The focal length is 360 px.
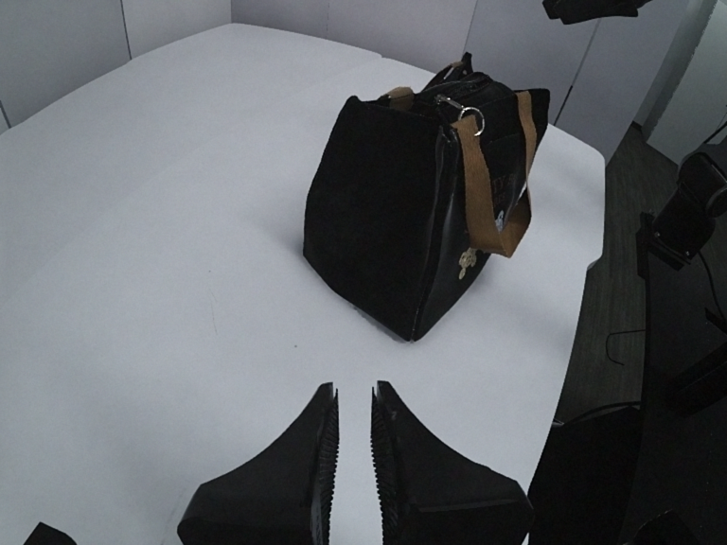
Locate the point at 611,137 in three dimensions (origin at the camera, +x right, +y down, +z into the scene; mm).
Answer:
(928, -506, 1064)

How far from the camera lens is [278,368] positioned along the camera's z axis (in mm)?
305

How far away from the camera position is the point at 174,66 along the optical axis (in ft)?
2.293

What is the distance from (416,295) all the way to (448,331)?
86 millimetres

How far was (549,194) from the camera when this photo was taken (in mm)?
524

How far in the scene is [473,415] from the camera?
0.975ft

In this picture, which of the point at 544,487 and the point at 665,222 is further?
the point at 544,487

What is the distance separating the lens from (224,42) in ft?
2.696

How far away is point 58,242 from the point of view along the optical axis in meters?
0.352

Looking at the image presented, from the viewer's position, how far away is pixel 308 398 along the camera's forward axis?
292mm

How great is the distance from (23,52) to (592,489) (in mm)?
1458

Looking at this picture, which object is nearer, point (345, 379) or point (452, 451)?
point (452, 451)

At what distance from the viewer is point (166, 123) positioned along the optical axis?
0.530 meters

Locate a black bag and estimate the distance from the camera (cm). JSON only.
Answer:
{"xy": [427, 219], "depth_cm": 28.0}

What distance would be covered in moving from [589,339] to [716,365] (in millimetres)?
1156

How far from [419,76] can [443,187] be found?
67.5cm

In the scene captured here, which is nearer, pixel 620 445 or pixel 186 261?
pixel 186 261

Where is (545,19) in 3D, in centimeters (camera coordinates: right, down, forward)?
(46.5, -64.7, 67.8)
